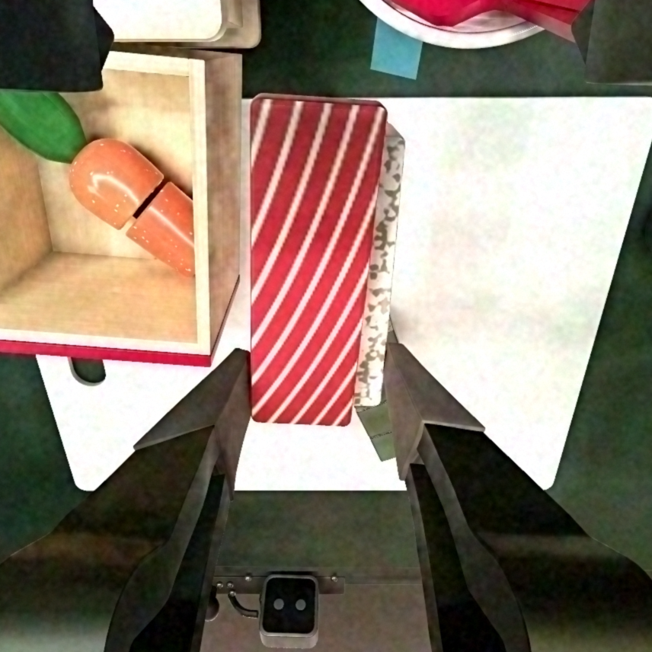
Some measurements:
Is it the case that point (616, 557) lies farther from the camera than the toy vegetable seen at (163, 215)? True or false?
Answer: false
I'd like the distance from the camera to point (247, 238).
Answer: Point (247, 238) appears at a camera distance of 11.1 inches.
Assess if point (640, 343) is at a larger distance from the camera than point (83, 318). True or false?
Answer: true
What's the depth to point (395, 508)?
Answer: In camera coordinates, point (395, 508) has a depth of 15.7 inches.
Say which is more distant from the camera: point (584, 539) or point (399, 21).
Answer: Of point (584, 539) and point (399, 21), the camera is farther from point (399, 21).
